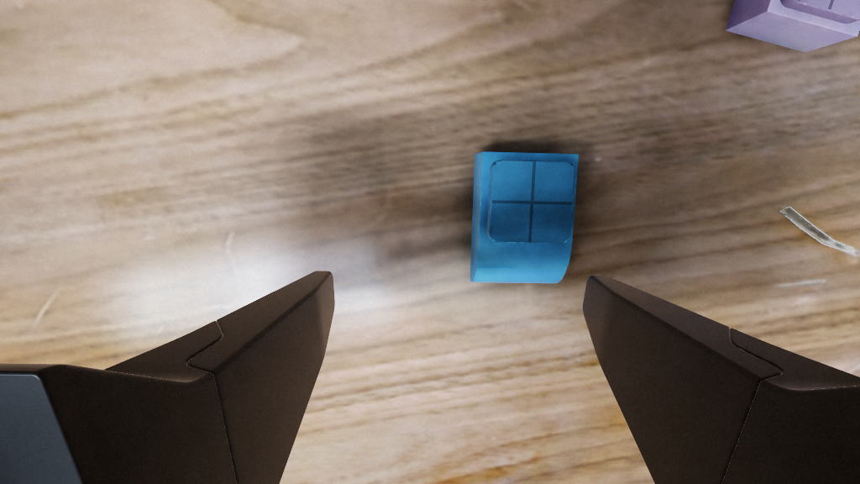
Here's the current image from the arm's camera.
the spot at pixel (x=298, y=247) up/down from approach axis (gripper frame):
11 mm down
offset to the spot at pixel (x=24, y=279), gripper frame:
157 mm to the left, 21 mm down, 48 mm forward
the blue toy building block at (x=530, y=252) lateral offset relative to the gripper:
27 mm to the right
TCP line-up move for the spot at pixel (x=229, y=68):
77 mm to the left, 51 mm up
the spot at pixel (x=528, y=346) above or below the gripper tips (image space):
below
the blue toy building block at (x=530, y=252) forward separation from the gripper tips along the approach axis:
39 mm
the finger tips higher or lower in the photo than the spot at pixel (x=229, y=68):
lower
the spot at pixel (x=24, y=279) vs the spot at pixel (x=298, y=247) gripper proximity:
the spot at pixel (x=298, y=247)
